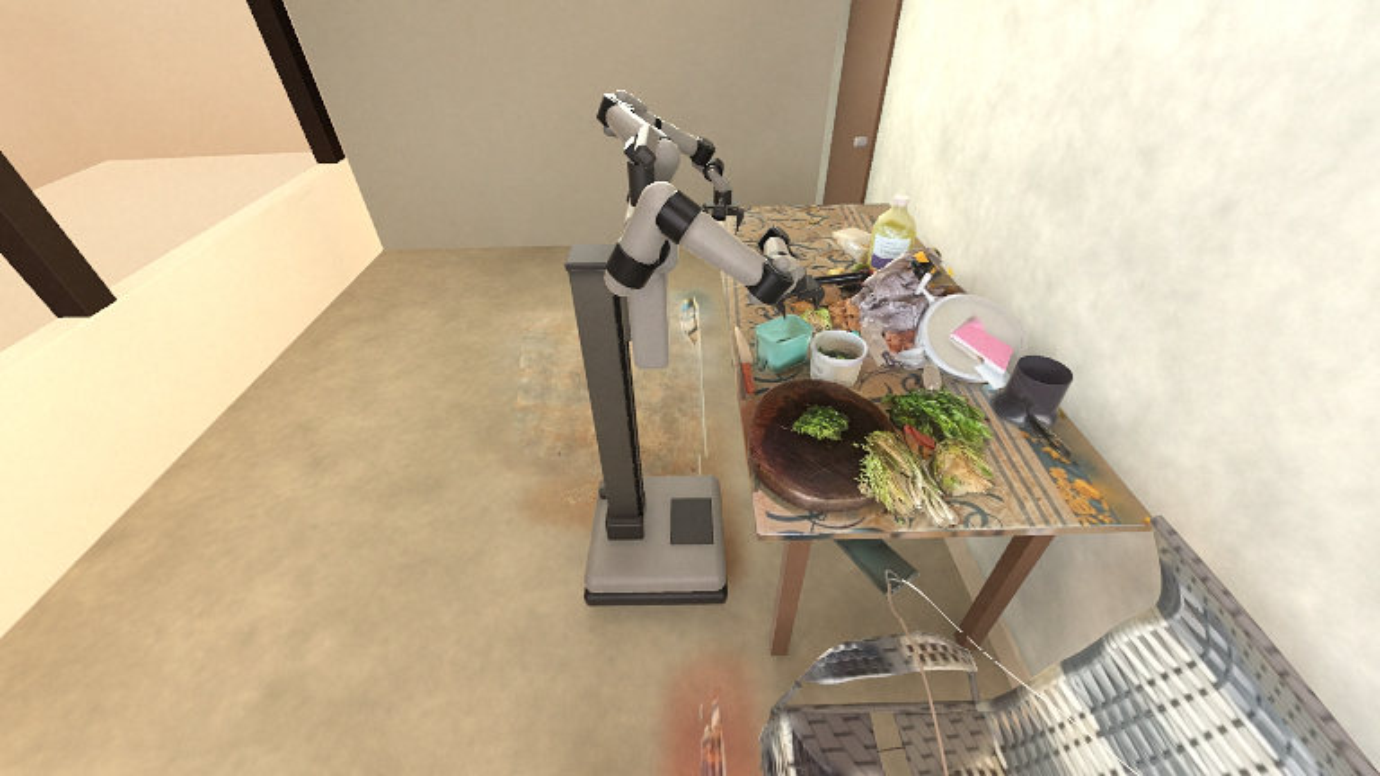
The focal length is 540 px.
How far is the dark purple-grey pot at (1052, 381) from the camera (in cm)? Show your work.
Physical size ≈ 19.0 cm
Edges: (1019, 425), (1045, 357)
Size in pixels = √((1045 − 1019)² + (425 − 357)²) = 73 px
Depth = focal length × physical size ÷ size in pixels = 540 × 19.0 ÷ 73 = 140.5 cm
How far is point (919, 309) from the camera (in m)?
1.596
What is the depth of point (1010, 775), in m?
1.160
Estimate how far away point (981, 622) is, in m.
1.640
